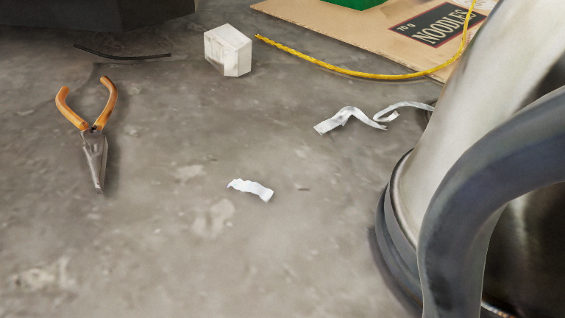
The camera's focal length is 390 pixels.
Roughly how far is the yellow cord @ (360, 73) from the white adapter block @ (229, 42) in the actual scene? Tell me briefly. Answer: About 150 millimetres, straight-line.
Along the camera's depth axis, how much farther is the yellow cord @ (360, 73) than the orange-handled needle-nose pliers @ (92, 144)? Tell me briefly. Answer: by 135 millimetres
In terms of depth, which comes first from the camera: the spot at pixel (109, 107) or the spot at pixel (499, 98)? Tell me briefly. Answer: The spot at pixel (499, 98) is closer to the camera.
